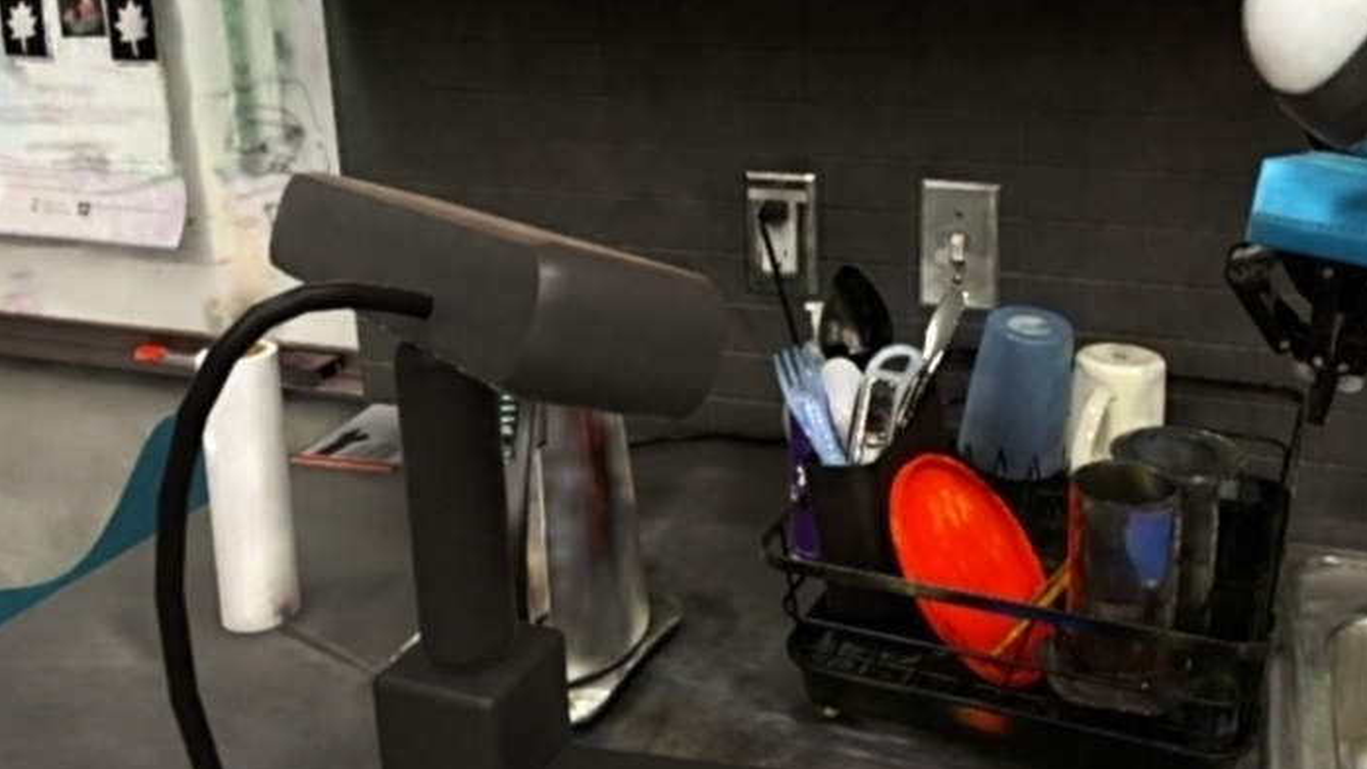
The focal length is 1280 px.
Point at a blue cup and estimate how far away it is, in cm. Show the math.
Position in the image: (1016, 358)
Endpoints: (1008, 478), (1025, 306)
Apparent size = √((1025 - 1008)² + (478 - 306)²) = 173 px
Actual size ≈ 14.1 cm
Distance from the camera = focal length · actual size / apparent size = 1280 · 14.1 / 173 = 104.3 cm
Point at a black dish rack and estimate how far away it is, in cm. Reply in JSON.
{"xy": [897, 587], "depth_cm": 73.7}
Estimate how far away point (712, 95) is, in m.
1.148
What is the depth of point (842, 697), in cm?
78.8
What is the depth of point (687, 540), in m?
1.044
